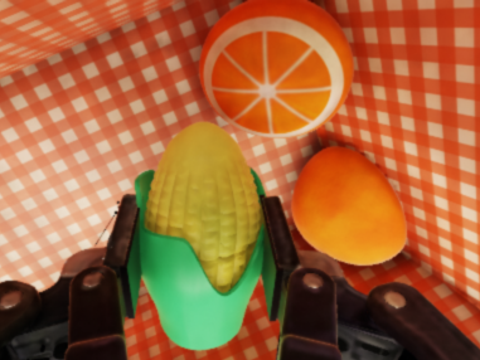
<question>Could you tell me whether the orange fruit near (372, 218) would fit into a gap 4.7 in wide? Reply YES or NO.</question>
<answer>YES.</answer>
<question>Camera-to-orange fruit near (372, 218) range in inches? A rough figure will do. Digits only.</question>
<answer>6</answer>
